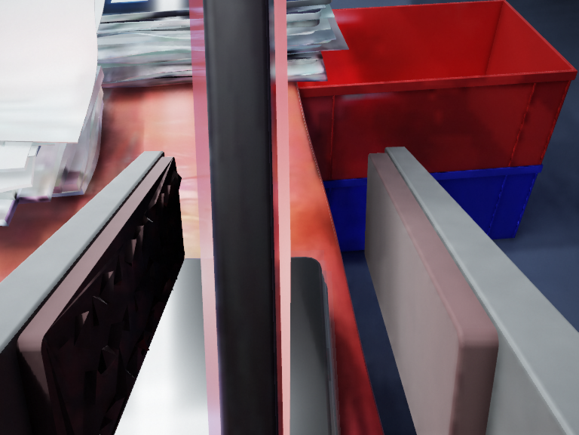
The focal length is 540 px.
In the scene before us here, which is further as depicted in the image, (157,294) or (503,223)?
(503,223)

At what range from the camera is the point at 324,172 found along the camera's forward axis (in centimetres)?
128.3

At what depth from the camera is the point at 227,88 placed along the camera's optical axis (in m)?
0.061

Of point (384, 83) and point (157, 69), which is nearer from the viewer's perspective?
point (157, 69)

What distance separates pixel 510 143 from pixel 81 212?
133.7 centimetres

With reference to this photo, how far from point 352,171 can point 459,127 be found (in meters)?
0.260

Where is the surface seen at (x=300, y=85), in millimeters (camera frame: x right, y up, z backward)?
(31, 378, -1563)

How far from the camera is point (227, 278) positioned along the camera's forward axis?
0.211ft

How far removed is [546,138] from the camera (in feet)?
4.183

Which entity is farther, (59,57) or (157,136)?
(157,136)

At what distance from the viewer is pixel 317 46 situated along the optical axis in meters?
0.626

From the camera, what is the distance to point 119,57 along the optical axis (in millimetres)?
583

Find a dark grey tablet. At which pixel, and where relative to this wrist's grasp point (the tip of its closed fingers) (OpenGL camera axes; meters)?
(249, 41), offset (-0.002, 0.017, 0.036)

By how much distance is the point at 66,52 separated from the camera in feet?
1.500

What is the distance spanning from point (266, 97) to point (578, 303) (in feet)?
4.812

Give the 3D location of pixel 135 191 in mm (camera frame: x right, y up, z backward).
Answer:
(-21, 4, -75)

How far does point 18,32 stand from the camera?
0.471 m

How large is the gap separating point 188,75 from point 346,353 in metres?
0.406
